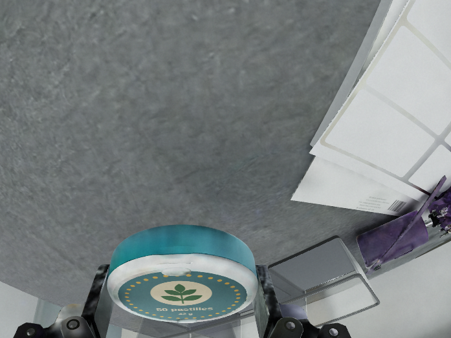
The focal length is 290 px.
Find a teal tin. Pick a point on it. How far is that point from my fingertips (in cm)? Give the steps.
Where the fingertips would meet: at (182, 268), depth ≈ 16.0 cm
Teal tin: at (169, 240), depth ≈ 12.2 cm
Forward = object depth - fingertip depth = 12.2 - 16.0 = -3.8 cm
Right of the fingertips ≈ -0.5 cm
Down from the fingertips ≈ -2.0 cm
Distance = sqrt(forward^2 + right^2 + down^2) = sqrt((-3.8)^2 + (-0.5)^2 + (-2.0)^2) = 4.3 cm
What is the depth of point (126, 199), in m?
0.235
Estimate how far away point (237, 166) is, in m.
0.207
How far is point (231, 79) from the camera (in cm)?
15.6
